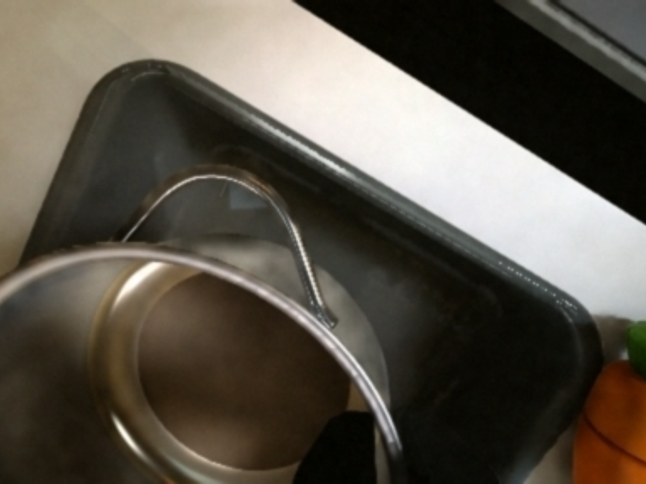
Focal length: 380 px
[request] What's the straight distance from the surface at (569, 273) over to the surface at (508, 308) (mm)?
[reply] 59 millimetres
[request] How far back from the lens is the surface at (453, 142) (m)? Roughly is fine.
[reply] 0.15 metres
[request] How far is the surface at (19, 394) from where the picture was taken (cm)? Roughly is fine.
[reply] 12 centimetres
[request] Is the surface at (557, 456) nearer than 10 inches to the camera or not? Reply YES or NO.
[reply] YES
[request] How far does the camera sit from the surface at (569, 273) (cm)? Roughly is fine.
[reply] 15 centimetres
